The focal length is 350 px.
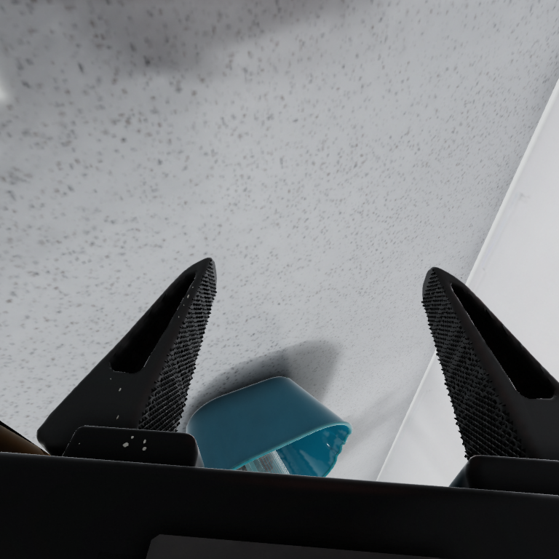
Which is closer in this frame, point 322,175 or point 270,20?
point 270,20

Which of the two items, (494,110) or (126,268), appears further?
(494,110)

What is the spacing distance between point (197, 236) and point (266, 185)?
0.06m

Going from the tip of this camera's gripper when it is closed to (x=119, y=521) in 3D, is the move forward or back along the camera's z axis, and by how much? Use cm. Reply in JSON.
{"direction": "back", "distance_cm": 7.7}

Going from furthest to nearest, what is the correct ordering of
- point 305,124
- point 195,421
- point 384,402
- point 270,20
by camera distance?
point 384,402 > point 195,421 > point 305,124 > point 270,20

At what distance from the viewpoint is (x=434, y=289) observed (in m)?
0.11

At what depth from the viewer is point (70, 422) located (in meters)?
0.07

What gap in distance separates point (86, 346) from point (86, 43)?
20.1 cm

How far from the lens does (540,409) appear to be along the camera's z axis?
7.2 centimetres

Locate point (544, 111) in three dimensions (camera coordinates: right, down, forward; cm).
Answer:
(26.7, -16.9, 35.5)

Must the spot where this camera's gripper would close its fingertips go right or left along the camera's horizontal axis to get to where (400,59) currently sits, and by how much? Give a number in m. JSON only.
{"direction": "right", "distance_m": 0.069}

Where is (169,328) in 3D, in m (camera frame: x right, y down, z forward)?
(-0.028, 0.013, 0.091)

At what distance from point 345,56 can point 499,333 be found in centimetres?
20.2

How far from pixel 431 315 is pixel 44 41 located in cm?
19.4

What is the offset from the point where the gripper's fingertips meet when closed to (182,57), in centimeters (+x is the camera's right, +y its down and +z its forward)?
(-6.4, -11.3, 5.7)

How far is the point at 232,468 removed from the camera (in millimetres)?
318

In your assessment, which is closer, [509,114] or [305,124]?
[305,124]

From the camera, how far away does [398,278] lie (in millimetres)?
428

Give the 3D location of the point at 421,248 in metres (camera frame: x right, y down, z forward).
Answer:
(0.165, -0.036, 0.410)

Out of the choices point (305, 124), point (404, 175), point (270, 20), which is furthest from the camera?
point (404, 175)

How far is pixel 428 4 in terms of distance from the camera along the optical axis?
22.6 centimetres

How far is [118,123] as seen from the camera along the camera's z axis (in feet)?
0.61

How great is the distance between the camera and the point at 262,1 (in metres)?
0.18

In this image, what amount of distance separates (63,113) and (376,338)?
0.45m

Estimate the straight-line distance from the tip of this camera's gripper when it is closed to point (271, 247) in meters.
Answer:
0.17

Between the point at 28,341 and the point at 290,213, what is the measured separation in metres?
0.21

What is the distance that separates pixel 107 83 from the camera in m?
0.17
